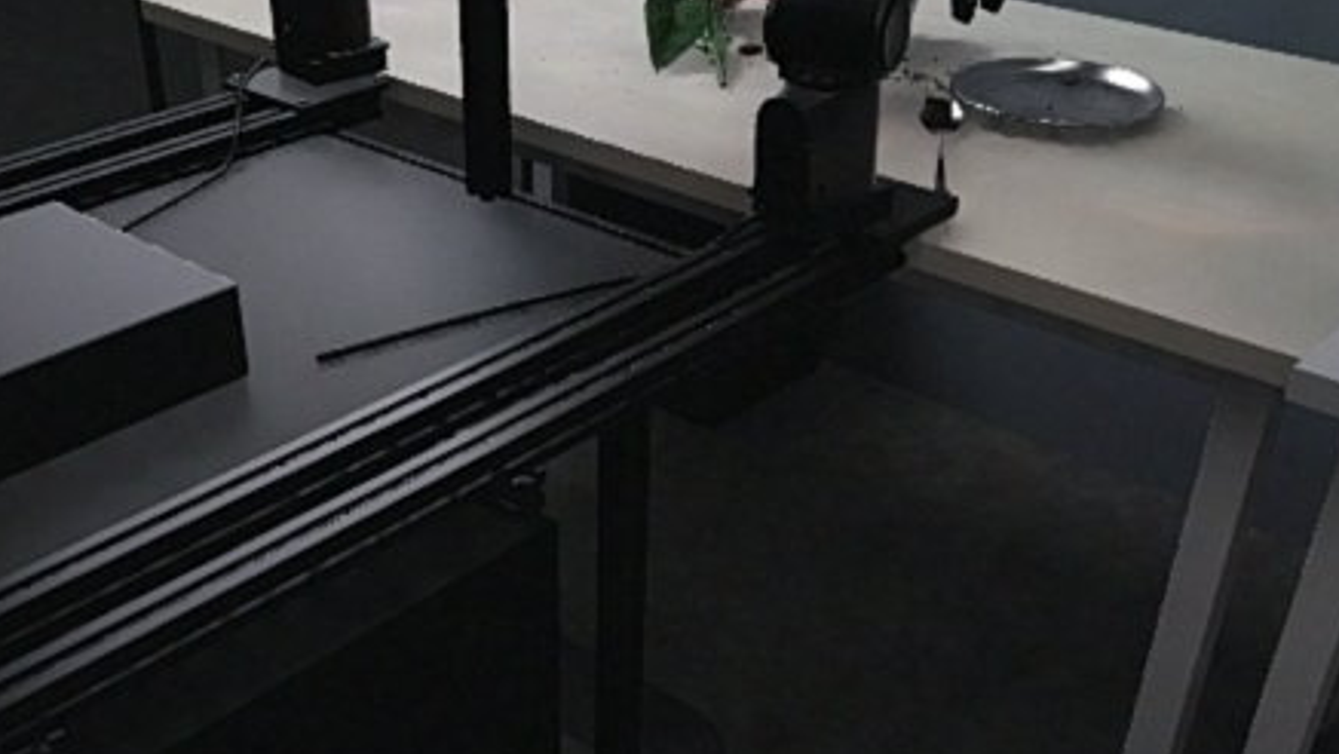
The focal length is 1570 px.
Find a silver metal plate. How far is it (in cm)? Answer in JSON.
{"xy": [1110, 90], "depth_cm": 156.0}
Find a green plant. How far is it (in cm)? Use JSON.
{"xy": [675, 32], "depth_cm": 163.8}
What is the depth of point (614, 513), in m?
1.284
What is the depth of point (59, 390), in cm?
100.1
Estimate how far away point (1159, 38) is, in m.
1.718
